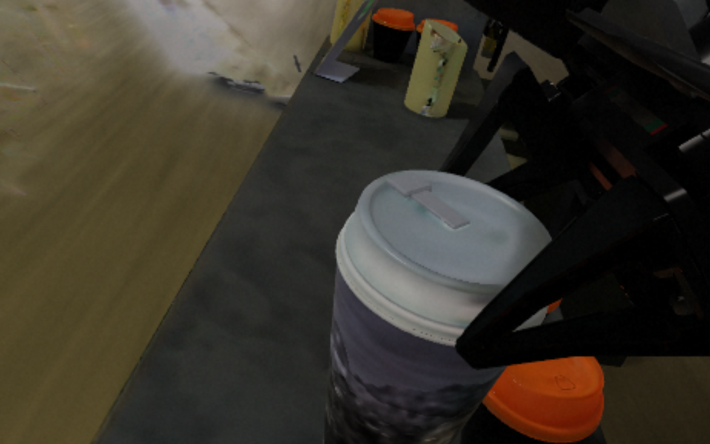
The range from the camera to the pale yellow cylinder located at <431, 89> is 35.6 inches.
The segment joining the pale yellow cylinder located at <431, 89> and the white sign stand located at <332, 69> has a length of 8.5 inches.
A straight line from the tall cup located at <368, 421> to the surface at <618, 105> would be 6.1 inches long.
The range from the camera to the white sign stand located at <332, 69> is 40.5 inches.
